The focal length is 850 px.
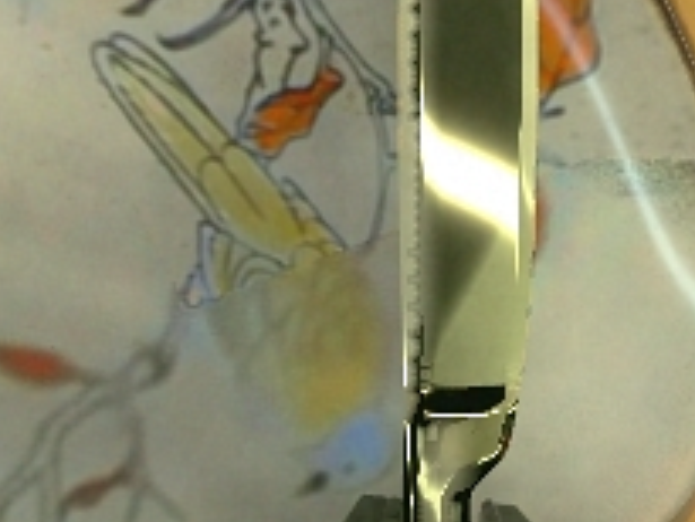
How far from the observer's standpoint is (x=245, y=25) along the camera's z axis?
0.150 m

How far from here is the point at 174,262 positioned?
0.564 feet

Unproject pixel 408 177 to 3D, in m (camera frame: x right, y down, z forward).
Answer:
(0.009, -0.011, 0.115)

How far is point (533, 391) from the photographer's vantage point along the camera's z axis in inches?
6.87

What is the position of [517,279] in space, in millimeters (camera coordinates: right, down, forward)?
(25, 3, 121)

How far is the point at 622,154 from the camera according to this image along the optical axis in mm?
145

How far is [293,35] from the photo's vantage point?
15.0 cm

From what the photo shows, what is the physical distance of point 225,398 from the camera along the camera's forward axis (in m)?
0.184

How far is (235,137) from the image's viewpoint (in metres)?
0.159

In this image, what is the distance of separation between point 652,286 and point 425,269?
2.29 inches

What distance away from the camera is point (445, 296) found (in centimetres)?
12.2

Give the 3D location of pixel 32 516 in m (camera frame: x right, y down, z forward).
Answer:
(-0.069, 0.058, 0.199)

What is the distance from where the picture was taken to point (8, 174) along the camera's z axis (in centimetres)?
16.7
